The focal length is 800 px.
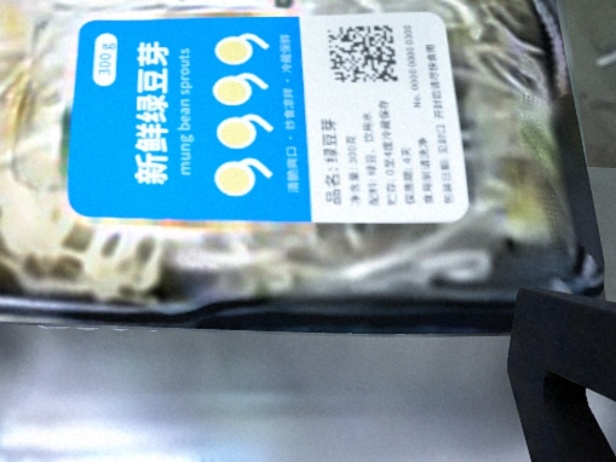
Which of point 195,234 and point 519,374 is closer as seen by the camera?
point 519,374

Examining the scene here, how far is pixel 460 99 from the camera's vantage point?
8.50 inches

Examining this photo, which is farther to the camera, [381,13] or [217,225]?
[381,13]

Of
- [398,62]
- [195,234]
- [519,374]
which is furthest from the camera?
[398,62]

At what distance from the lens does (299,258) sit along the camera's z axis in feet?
0.66

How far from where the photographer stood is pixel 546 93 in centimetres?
22.8

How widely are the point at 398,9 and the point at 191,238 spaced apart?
0.09 metres

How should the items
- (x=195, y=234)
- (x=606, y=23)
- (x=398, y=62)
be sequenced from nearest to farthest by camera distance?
1. (x=195, y=234)
2. (x=398, y=62)
3. (x=606, y=23)

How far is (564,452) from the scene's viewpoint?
103mm

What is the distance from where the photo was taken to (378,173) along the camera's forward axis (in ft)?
0.68

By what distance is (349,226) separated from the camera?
0.20 m

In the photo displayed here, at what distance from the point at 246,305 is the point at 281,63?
66 mm

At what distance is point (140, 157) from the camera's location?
0.20m

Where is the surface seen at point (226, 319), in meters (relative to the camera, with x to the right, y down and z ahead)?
(-0.020, 0.022, 0.198)

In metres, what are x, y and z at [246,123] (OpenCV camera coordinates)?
(-0.016, -0.028, 0.208)

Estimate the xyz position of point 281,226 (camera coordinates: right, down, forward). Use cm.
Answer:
(-0.7, -0.1, 20.1)

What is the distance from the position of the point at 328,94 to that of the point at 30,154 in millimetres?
78

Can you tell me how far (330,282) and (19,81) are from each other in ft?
0.32

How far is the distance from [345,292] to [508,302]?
41 mm

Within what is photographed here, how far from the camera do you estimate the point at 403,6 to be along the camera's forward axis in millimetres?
227

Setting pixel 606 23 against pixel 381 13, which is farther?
pixel 606 23

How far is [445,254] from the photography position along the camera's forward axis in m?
0.20
